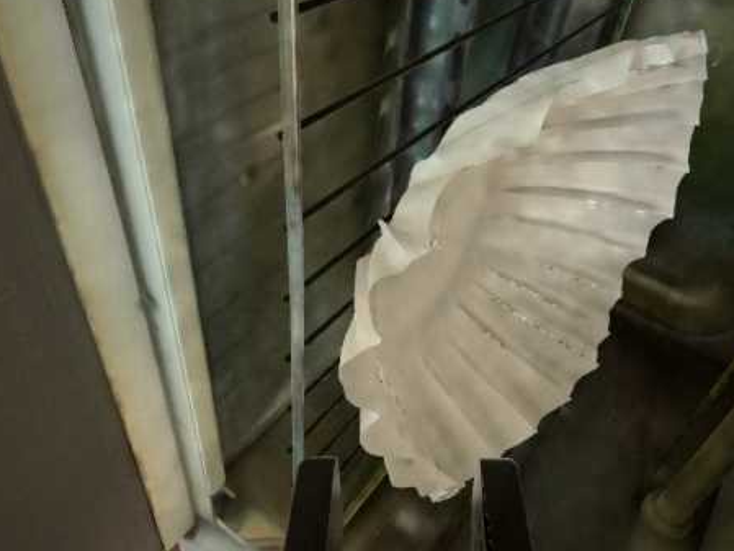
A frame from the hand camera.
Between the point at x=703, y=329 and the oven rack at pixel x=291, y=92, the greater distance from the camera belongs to the point at x=703, y=329.
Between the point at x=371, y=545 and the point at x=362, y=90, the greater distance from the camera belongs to the point at x=371, y=545.
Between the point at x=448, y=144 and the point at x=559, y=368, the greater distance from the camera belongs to the point at x=559, y=368.
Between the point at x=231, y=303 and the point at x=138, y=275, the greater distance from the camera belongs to the point at x=231, y=303.
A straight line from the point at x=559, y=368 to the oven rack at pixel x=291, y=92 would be 17.4 cm long.
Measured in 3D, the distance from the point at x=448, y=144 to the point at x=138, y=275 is 8.2 cm.
